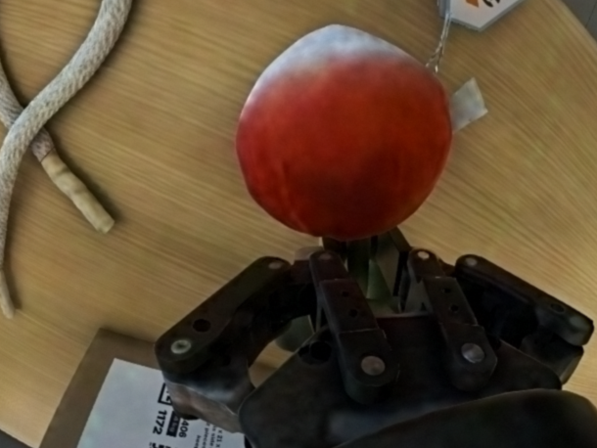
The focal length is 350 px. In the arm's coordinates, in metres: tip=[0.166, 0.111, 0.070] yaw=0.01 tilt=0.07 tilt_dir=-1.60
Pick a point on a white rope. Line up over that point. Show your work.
White rope: pixel (94, 50)
Going straight down, the gripper lands at: (344, 203)
Gap right in the image ≈ -0.134 m
Gap up in the image ≈ 0.097 m
Image right, in the arm's axes = (cos(yaw), sin(yaw)) = (cos(0.01), sin(0.01)) = (1.000, 0.010)
Image up, in the arm's axes = (-sin(yaw), cos(yaw)) = (-0.010, 1.000)
Move = gap right × image right + gap up × image up = -0.134 × (1.000, 0.010) + 0.097 × (-0.010, 1.000) = (-0.135, 0.096) m
Target = tip + move = (0.166, 0.111) + (-0.135, 0.096) = (0.031, 0.207) m
Distance to move = √((-0.135)² + 0.096²) = 0.166 m
Lined up before moving (within 0.02 m)? 0.166 ≥ 0.02, so no
